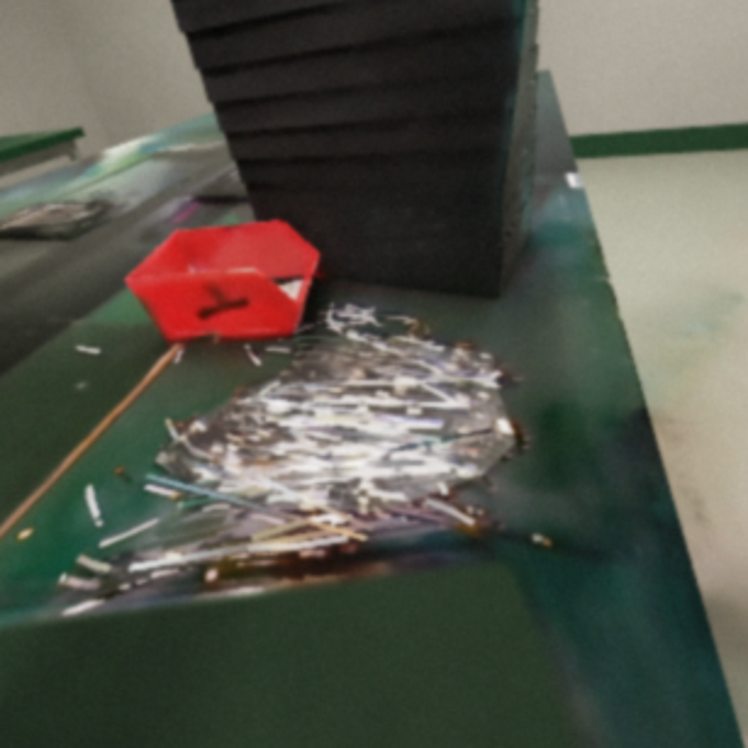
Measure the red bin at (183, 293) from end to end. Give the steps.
Physical span ≈ 16.4 cm
Edges: (134, 294), (313, 276)
Span in pixels = √((313 − 134)² + (294 − 276)²) = 180 px
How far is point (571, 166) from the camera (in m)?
0.632
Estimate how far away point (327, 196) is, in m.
0.400
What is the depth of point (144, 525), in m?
0.246
